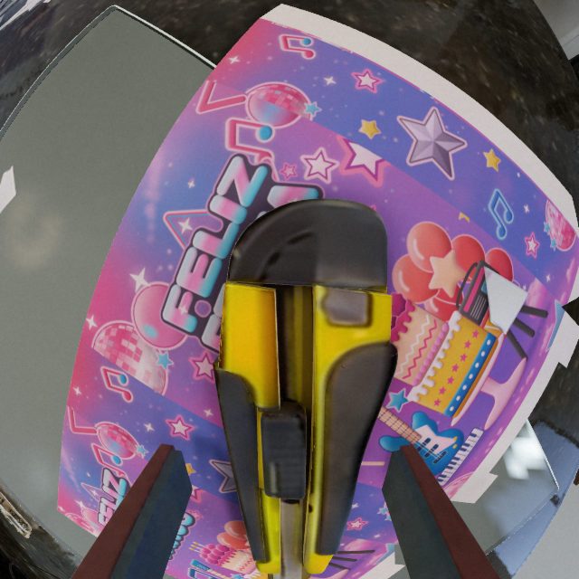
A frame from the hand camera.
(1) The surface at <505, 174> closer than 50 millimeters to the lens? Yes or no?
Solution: no
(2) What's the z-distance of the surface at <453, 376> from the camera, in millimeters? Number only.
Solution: 89
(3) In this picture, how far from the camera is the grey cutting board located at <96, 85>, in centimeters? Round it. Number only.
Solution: 8
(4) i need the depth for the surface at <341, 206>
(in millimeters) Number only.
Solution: 66
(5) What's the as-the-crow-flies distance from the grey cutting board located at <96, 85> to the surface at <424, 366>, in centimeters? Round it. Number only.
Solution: 17
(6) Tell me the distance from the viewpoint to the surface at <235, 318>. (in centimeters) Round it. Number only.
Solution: 7
